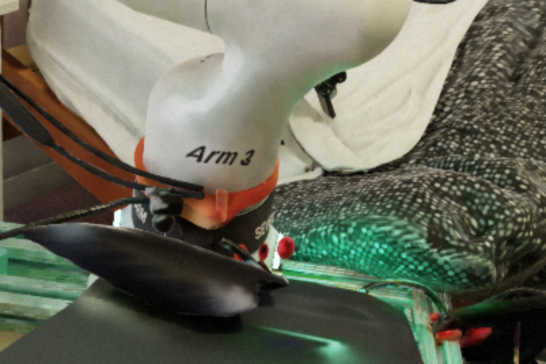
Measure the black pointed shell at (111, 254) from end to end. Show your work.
Real span ≈ 16.6 cm
Edges: (30, 227), (257, 303)
Span in pixels = √((257 - 30)² + (303 - 227)²) = 239 px
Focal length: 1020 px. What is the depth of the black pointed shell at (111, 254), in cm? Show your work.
Distance from the camera = focal length × real span / span in pixels = 1020 × 16.6 / 239 = 70.8 cm
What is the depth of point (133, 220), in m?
0.851
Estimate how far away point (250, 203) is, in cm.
81.3
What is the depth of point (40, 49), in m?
1.680
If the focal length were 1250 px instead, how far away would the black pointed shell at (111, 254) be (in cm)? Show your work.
Distance from the camera = focal length × real span / span in pixels = 1250 × 16.6 / 239 = 86.8 cm
